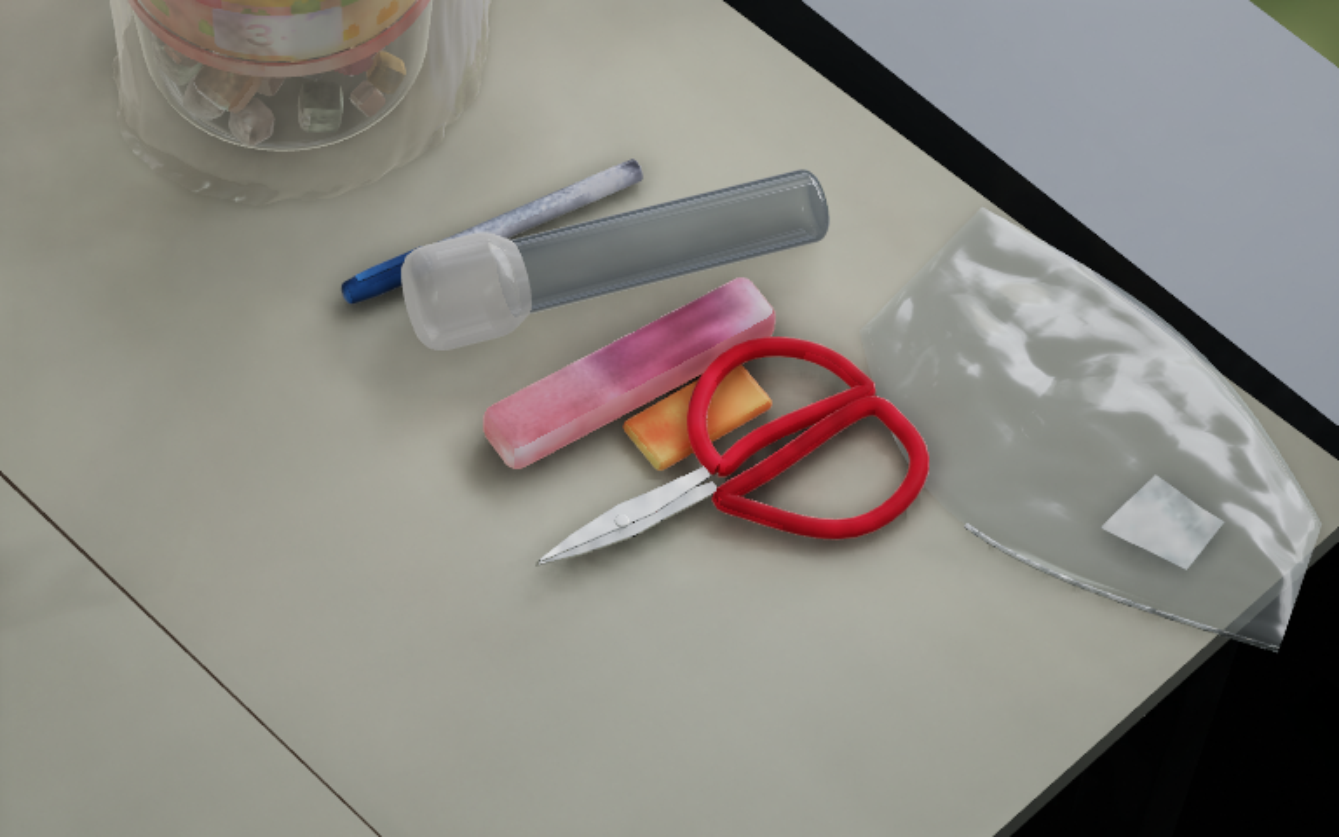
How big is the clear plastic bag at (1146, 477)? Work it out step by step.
True span ≈ 21.7 cm
Edges: (885, 304), (1302, 581)
Apparent span = √((1302 - 885)² + (581 - 304)²) = 501 px
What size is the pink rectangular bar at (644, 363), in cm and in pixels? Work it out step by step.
True span ≈ 13.7 cm
Edges: (492, 444), (767, 299)
Apparent span = √((767 - 492)² + (444 - 299)²) = 311 px
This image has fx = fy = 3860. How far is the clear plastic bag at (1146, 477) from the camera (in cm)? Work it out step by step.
Distance from the camera = focal length × true span / apparent span = 3860 × 21.7 / 501 = 167.2 cm
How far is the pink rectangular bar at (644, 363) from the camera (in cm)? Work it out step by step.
Distance from the camera = focal length × true span / apparent span = 3860 × 13.7 / 311 = 170.0 cm
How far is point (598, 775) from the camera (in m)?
1.55
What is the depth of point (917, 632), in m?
1.59
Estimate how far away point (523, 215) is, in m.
1.69
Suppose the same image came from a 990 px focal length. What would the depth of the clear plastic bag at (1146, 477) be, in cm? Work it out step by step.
Distance from the camera = focal length × true span / apparent span = 990 × 21.7 / 501 = 42.9 cm
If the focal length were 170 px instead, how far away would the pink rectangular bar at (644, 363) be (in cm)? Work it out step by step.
Distance from the camera = focal length × true span / apparent span = 170 × 13.7 / 311 = 7.5 cm
